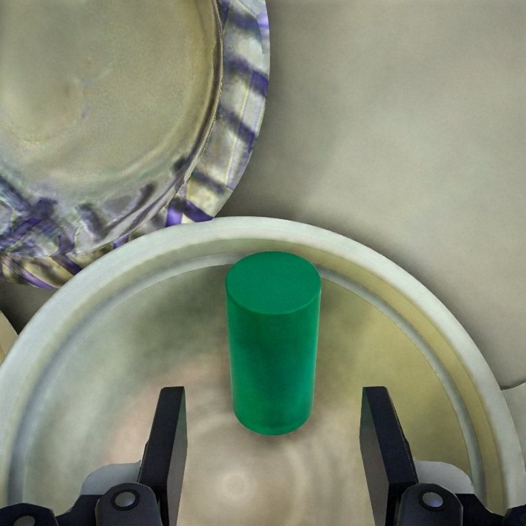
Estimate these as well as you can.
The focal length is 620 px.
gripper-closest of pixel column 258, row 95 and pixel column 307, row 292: pixel column 307, row 292
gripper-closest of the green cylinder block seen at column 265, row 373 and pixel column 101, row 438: the green cylinder block seen at column 265, row 373
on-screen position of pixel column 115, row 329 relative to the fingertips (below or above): above
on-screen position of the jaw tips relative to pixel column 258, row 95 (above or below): below
